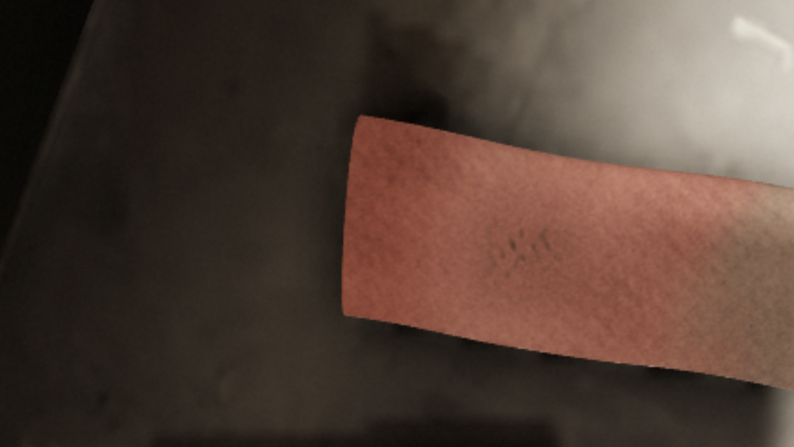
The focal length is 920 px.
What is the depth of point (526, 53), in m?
0.130
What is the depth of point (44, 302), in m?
0.139
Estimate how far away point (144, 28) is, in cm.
13.2
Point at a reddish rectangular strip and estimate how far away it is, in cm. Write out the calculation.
Pixel: (758, 246)
Edge pixels: (635, 364), (668, 171)
Size in the image = sqrt((668 - 635)**2 + (364 - 171)**2) = 196 px
Actual size ~ 2.8 cm
Distance = focal length * actual size / size in the image = 920 * 2.8 / 196 = 13.1 cm
